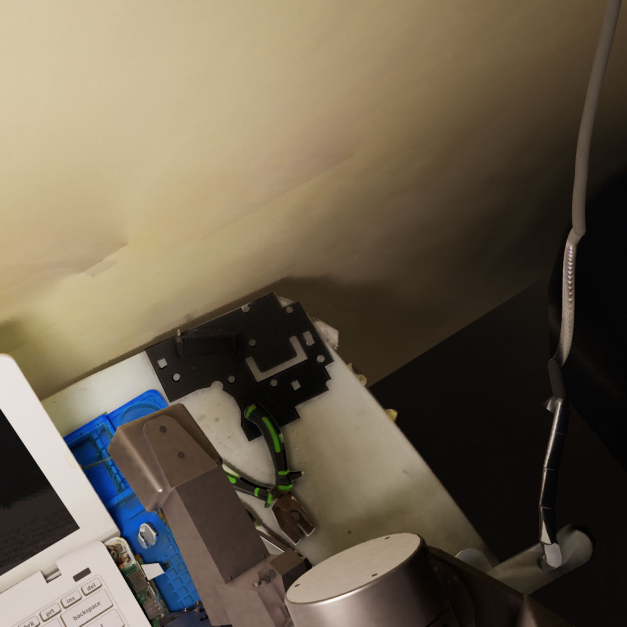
| the flat black sheet at pixel 262,321 camera depth (millimetres) | 693 |
| lens-to-point 146,451 distance (millimetres) | 411 |
| point 578,542 depth value (millimetres) | 612 |
| measured depth of point 278,305 (millimetres) | 701 |
